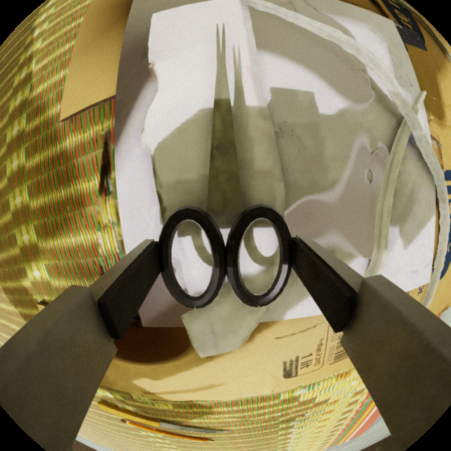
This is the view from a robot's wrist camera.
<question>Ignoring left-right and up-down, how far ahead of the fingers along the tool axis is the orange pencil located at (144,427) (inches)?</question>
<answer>0.6 in</answer>
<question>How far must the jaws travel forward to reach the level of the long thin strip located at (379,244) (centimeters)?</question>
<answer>1.7 cm</answer>
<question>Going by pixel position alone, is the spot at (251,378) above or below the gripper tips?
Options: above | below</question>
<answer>below</answer>
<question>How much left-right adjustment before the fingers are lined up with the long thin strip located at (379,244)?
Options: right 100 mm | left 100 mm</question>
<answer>right 100 mm</answer>
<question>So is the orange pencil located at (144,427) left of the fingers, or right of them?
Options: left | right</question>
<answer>left</answer>
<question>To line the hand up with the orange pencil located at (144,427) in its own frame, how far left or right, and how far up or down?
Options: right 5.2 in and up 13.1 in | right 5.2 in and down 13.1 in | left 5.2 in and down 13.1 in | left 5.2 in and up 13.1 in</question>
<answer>left 5.2 in and down 13.1 in</answer>
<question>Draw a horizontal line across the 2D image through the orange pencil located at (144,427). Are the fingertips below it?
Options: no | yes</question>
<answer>no</answer>
